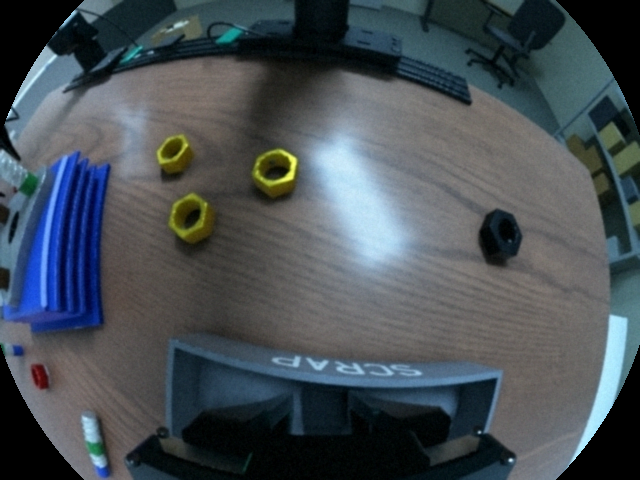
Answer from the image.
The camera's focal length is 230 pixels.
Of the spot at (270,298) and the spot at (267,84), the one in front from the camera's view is the spot at (270,298).
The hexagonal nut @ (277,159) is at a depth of 162mm.
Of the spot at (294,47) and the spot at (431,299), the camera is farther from the spot at (294,47).
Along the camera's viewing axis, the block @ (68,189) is 111mm out.
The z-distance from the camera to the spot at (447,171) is 178mm.
